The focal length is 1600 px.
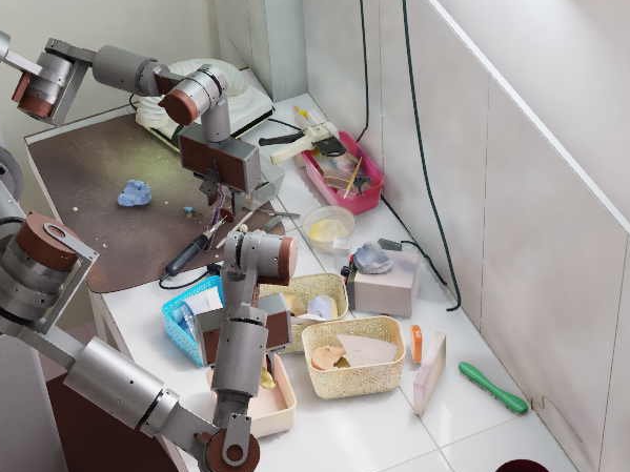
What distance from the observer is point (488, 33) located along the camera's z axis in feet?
8.043

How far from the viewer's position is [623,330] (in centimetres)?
231.7

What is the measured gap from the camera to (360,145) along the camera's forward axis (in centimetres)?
318.6

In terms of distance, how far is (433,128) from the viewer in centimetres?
277.1

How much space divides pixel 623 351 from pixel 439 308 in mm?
638

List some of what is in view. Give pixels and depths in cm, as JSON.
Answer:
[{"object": "cream dispensing gun", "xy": [315, 136], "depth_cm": 313.5}, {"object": "cream basket", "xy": [356, 381], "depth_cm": 276.3}]

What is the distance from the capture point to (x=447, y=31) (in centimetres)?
257.0

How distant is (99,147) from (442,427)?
100.5cm

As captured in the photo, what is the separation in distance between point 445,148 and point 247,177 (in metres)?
0.382

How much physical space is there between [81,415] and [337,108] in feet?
2.817

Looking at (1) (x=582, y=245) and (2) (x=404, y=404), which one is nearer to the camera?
(1) (x=582, y=245)

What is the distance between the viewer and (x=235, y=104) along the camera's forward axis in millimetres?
3252

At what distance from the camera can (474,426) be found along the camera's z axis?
2.737 meters

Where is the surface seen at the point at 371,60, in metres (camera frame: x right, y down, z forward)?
(0.105, -0.324, 2.957)

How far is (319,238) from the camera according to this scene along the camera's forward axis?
120.54 inches

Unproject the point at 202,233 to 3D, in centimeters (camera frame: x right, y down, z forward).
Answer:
(-21.5, -0.4, 306.3)

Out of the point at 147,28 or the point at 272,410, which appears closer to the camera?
the point at 272,410

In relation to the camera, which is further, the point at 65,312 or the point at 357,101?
the point at 65,312
